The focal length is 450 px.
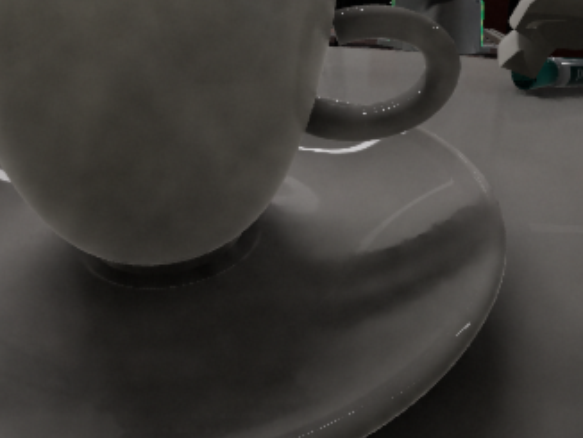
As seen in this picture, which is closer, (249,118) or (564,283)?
(249,118)

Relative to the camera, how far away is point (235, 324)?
0.209ft

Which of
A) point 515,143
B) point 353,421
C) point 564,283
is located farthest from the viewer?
point 515,143

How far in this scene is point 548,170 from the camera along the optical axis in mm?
124

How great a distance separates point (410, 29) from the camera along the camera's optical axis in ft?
0.202

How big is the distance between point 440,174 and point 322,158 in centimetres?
3.3

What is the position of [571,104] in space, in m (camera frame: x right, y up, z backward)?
(0.142, 0.056, -0.192)

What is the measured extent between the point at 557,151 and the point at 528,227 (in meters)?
0.061

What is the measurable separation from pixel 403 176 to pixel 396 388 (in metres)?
0.061

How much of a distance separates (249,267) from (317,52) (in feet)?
0.122

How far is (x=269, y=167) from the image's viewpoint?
2.42 inches

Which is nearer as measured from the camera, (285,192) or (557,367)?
(557,367)

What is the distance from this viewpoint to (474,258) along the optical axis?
59mm

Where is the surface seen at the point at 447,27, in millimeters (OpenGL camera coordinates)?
(226, 278, -585)

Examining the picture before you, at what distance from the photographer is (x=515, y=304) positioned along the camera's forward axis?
7.5cm

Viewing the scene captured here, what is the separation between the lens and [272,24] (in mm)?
46

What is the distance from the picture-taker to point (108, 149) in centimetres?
4.6
